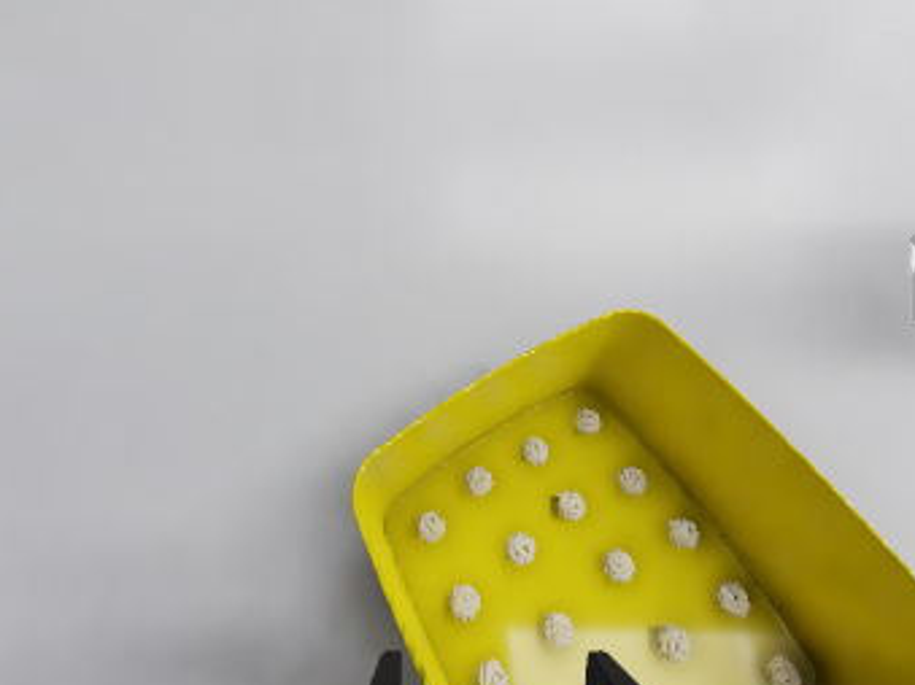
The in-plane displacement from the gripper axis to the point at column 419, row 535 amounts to 1.0 centimeters to the left and 3.4 centimeters down.
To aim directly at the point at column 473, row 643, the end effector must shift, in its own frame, down.
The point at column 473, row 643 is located 8.1 centimeters from the end effector's fingertips.
